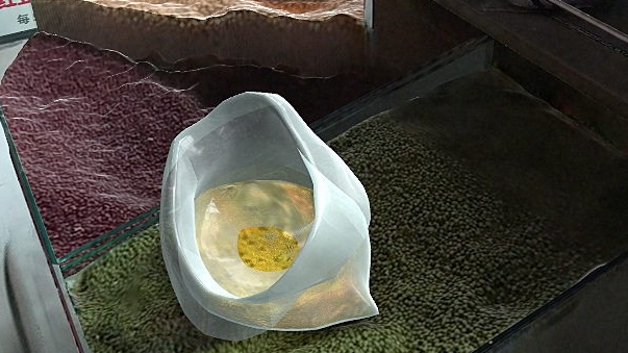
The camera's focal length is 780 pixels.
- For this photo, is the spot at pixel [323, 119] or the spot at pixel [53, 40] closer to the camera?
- The spot at pixel [323, 119]
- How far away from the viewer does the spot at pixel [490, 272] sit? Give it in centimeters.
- 65.8 cm
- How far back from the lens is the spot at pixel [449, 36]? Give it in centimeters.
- 94.1 cm
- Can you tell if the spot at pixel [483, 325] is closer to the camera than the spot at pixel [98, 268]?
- Yes
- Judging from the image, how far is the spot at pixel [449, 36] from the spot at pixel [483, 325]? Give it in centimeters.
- 43.3 cm
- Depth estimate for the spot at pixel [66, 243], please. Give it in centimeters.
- 94.4 cm
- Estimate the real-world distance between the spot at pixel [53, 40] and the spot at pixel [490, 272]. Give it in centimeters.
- 93.0 cm
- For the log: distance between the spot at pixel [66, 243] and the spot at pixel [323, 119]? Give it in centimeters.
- 35.8 cm
